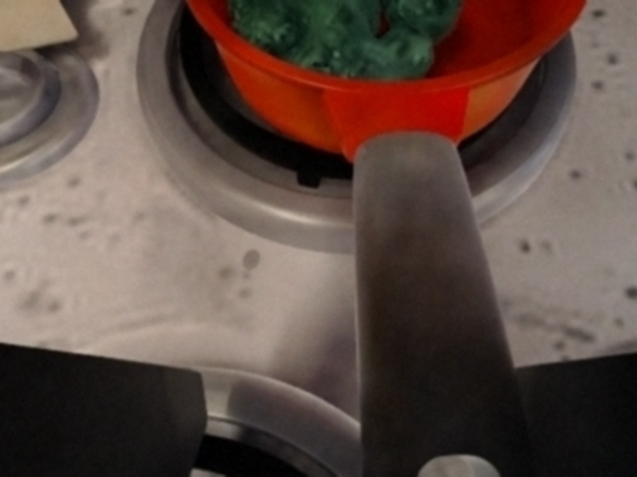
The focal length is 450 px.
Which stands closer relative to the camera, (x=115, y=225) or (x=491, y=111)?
(x=491, y=111)

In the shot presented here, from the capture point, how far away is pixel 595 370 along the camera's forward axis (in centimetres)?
4.8

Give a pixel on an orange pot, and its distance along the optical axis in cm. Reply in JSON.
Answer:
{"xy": [418, 348], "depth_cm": 5.1}

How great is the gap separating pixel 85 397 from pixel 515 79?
0.308 feet

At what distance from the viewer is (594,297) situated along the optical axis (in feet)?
0.37

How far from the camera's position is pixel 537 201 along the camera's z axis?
12.4cm

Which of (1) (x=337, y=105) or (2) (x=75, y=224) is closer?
(1) (x=337, y=105)

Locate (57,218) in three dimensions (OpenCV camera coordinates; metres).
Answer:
(-0.073, -0.006, 0.130)

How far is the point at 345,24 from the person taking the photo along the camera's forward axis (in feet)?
0.31

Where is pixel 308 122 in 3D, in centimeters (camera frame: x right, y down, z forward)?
(-0.2, -2.5, 9.9)

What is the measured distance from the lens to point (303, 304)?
116 millimetres

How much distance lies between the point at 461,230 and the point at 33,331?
11.0 centimetres

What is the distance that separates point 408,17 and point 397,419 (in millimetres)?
89

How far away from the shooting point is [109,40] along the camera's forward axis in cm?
15.6

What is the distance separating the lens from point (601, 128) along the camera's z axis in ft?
0.43

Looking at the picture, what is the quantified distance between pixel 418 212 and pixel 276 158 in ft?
0.20

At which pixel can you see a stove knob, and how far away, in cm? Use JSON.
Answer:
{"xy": [6, 115], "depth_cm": 13.0}

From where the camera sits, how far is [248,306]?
0.12 m

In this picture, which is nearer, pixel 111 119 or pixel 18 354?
pixel 18 354
